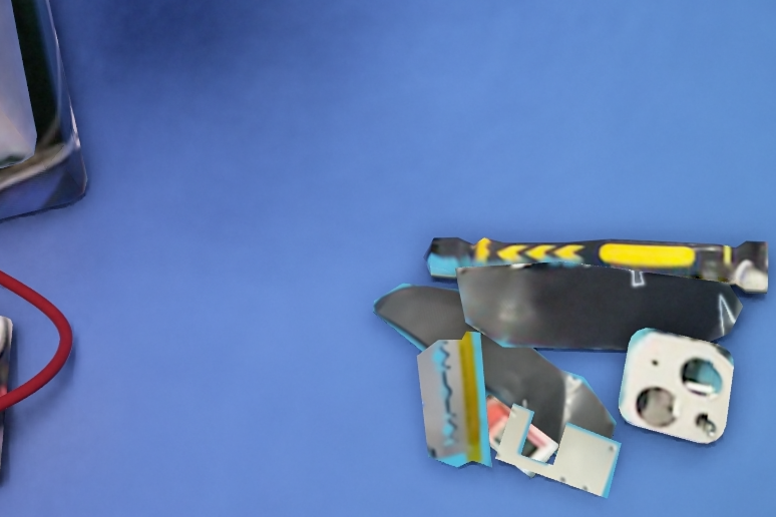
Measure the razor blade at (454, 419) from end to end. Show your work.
Real size ≈ 4.5 cm
Edges: (448, 339), (459, 466)
Size in the image = √((459 − 448)² + (466 − 339)²) = 127 px
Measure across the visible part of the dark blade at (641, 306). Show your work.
Real size ≈ 9.6 cm
Edges: (462, 302), (741, 309)
Size in the image = √((741 − 462)² + (309 − 302)²) = 279 px
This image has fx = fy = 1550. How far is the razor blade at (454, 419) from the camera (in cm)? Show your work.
Depth = focal length × real size / size in the image = 1550 × 4.5 / 127 = 54.9 cm
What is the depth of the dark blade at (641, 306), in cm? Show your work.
Depth = focal length × real size / size in the image = 1550 × 9.6 / 279 = 53.3 cm
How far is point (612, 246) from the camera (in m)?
0.538
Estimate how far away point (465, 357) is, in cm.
53.6
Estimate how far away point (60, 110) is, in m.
0.566
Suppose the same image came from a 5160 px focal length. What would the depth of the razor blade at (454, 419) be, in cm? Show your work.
Depth = focal length × real size / size in the image = 5160 × 4.5 / 127 = 182.8 cm
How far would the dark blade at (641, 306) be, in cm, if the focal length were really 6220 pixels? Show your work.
Depth = focal length × real size / size in the image = 6220 × 9.6 / 279 = 214.0 cm
